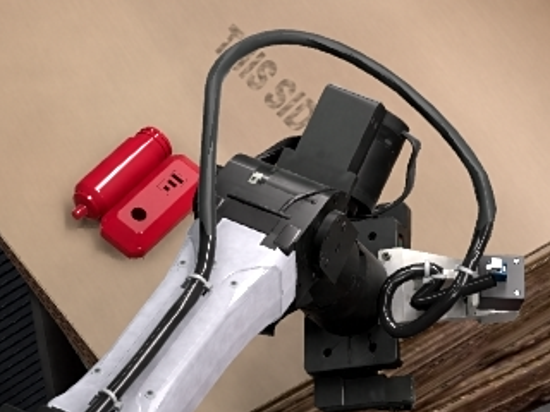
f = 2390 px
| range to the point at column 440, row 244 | 1.72 m |
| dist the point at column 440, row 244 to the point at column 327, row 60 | 0.21 m |
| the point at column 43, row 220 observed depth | 1.74 m |
